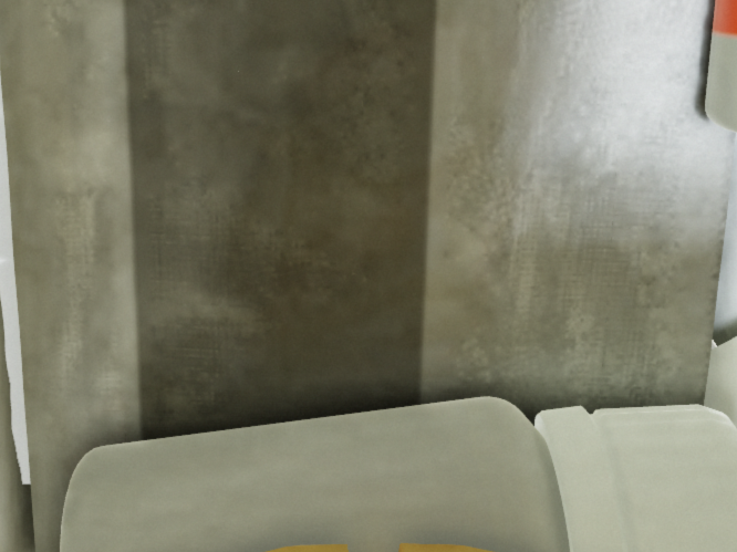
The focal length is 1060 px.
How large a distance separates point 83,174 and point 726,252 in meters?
0.07

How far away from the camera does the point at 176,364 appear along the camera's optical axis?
0.11 m

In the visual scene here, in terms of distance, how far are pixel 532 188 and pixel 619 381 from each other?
0.02 meters

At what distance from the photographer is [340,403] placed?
0.11 m

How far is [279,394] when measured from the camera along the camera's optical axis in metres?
0.11

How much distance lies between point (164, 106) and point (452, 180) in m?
0.03

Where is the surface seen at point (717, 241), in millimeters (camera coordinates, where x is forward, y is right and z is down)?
(105, 34, -3)

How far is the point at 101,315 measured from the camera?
0.348 feet

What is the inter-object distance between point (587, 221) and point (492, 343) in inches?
0.60

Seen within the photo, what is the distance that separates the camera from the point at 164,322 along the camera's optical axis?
0.348 feet

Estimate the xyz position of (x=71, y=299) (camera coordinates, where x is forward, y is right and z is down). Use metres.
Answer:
(0.105, -0.030, 0.002)

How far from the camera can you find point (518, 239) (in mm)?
104

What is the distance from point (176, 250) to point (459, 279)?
2.8 cm

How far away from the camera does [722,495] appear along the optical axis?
0.09 m

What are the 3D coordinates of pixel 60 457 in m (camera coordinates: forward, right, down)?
(0.111, -0.033, 0.019)

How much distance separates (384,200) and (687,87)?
1.19 inches

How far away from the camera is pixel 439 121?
0.10m

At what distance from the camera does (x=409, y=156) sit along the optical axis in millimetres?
100
